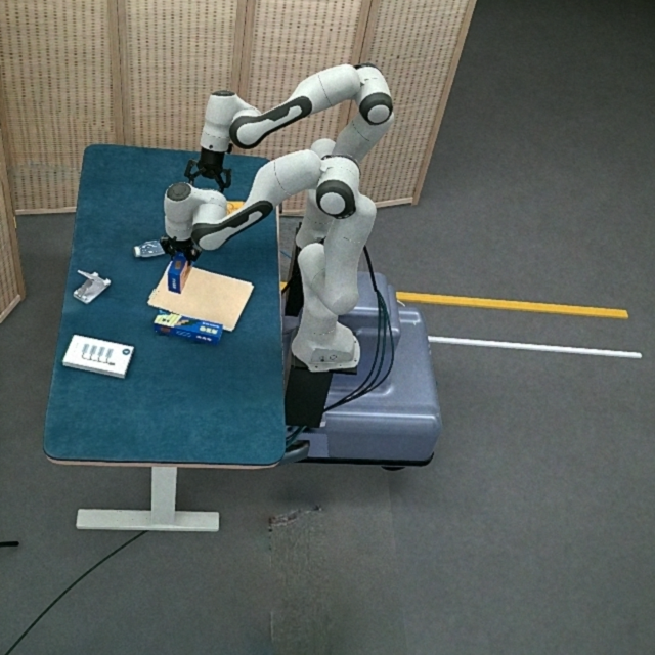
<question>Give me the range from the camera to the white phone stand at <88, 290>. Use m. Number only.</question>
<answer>3.09</answer>
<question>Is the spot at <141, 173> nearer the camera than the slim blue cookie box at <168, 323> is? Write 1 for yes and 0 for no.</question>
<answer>0</answer>
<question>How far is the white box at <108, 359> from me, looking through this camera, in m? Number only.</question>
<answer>2.90</answer>
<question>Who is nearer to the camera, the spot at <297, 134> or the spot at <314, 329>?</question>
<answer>spot at <314, 329></answer>
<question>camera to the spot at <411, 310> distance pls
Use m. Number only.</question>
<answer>3.71</answer>
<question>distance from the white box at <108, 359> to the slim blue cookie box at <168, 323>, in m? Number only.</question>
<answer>0.22</answer>
